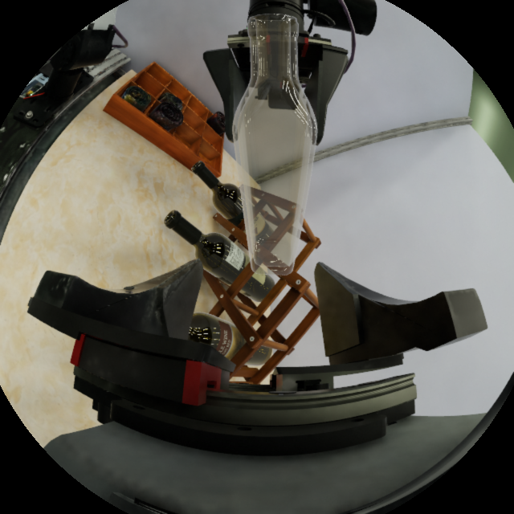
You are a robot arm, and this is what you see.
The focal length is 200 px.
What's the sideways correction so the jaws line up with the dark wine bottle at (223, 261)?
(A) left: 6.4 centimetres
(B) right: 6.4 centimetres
(A) left: 6.4 centimetres
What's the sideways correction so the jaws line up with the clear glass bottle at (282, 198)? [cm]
Right: 1.6 centimetres
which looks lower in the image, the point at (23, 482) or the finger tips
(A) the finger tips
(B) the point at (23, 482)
(B) the point at (23, 482)
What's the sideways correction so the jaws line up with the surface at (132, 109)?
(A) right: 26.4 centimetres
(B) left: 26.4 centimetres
(B) left: 26.4 centimetres
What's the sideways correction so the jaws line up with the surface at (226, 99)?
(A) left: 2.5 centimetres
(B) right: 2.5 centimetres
(A) left: 2.5 centimetres
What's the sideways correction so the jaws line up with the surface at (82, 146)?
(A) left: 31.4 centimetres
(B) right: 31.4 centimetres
(A) left: 31.4 centimetres
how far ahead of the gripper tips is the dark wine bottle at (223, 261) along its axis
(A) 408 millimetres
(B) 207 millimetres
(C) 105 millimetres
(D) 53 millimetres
(C) 105 millimetres
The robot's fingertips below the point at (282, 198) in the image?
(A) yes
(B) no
(A) yes
